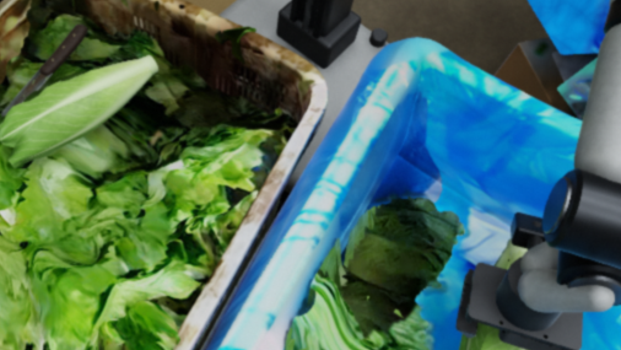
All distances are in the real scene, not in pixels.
The spot at (185,172) and the spot at (297,202) are 0.182 m apart.
Between the spot at (146,274) and the spot at (314,249), the distance is 0.226 m.
The estimated depth of the spot at (297,202) from the camera is 0.636 m.
In camera coordinates, the spot at (119,296) has a depth of 0.628 m.
